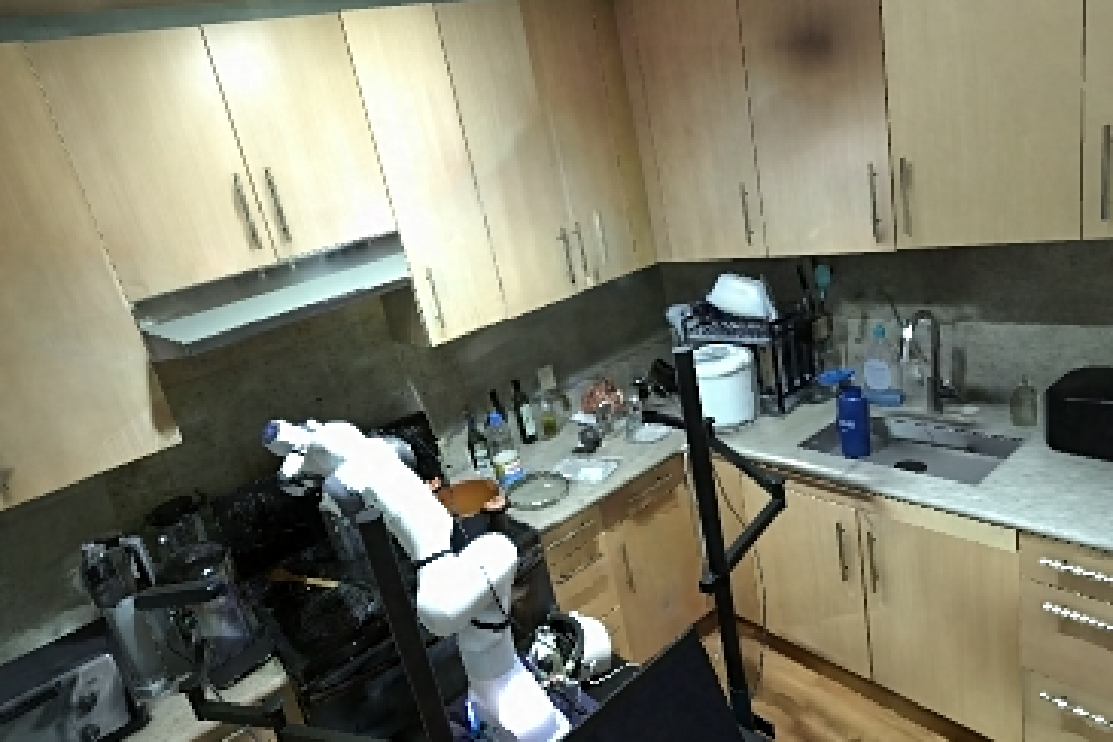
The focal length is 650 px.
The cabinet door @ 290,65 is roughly 38 centimetres across.
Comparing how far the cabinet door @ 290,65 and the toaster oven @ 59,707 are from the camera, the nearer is the toaster oven.
